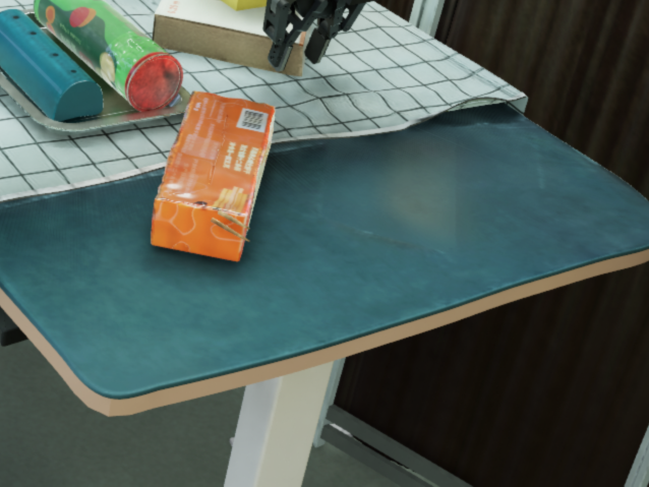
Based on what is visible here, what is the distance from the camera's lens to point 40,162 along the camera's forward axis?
1.370m

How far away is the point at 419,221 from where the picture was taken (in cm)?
142.6

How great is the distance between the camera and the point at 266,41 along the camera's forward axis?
1.607m

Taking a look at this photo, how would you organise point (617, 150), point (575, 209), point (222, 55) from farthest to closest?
1. point (617, 150)
2. point (222, 55)
3. point (575, 209)

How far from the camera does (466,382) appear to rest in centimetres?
204.0

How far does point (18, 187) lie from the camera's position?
1326mm

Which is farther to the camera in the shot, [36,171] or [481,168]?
[481,168]

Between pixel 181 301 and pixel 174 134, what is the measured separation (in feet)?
0.933

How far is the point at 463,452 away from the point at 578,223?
690mm

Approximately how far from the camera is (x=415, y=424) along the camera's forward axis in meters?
2.131

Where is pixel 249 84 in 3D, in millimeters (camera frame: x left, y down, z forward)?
(83, -176, 1585)

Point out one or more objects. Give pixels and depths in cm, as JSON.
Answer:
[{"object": "teal cylinder", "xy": [50, 63], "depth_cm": 144.8}, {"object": "orange snack package", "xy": [196, 215], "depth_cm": 126.7}, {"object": "green snack can", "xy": [77, 27], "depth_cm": 151.4}]

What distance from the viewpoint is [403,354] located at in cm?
209.5

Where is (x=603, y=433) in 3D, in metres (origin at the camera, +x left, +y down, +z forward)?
(-0.381, 0.260, 1.951)

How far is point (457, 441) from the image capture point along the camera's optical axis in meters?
2.089

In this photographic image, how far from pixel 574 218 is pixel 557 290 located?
411 millimetres

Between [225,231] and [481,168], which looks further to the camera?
[481,168]

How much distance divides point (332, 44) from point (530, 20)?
25.6 cm
